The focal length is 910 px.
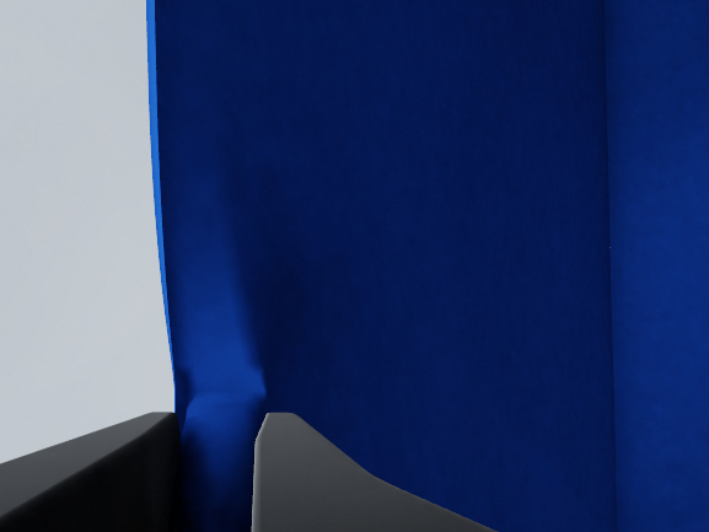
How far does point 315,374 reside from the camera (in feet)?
0.369

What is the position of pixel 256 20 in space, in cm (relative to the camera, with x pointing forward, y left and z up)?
(11.5, 1.2, 3.0)

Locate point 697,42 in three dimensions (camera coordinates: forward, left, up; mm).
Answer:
(234, -84, 54)

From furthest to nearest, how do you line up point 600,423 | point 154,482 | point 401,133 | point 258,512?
point 600,423, point 401,133, point 154,482, point 258,512

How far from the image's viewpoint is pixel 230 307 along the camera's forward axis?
0.320 feet

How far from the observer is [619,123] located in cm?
22.7

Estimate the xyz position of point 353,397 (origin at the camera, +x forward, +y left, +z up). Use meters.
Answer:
(0.124, 0.000, -0.018)

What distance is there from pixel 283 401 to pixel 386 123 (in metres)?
0.055

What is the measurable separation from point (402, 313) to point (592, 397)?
3.33 inches

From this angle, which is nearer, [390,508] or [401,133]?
[390,508]

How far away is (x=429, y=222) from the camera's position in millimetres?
147

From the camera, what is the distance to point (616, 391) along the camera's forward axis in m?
0.219

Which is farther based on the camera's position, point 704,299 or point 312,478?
point 704,299

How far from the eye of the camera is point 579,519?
0.194 meters

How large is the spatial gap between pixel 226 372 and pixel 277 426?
0.82 inches

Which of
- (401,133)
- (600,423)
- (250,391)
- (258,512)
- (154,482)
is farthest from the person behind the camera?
(600,423)

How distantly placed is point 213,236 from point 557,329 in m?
0.108

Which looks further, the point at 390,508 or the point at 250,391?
the point at 250,391

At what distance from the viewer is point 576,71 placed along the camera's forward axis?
210 millimetres

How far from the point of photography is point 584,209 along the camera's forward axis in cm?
20.8

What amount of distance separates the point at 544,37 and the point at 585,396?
0.077 m

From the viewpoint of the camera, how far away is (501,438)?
0.541ft

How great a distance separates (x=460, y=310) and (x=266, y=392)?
0.219ft
